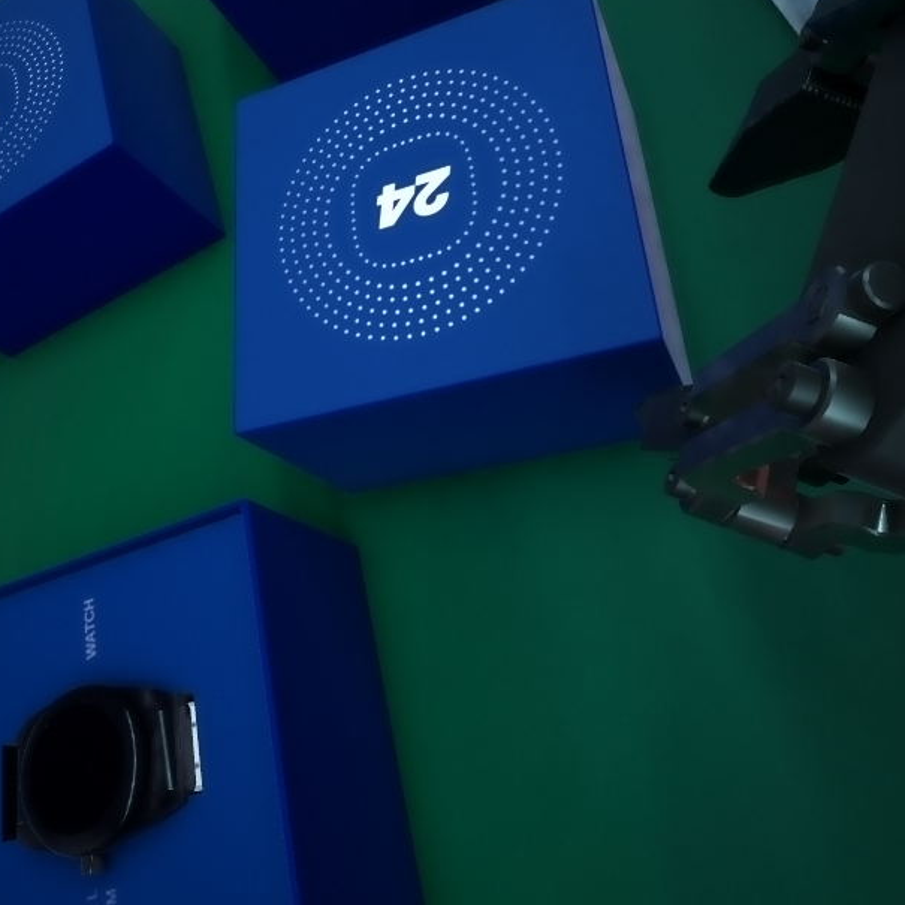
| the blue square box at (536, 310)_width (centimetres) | 12.9 |
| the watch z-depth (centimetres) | 24.7 |
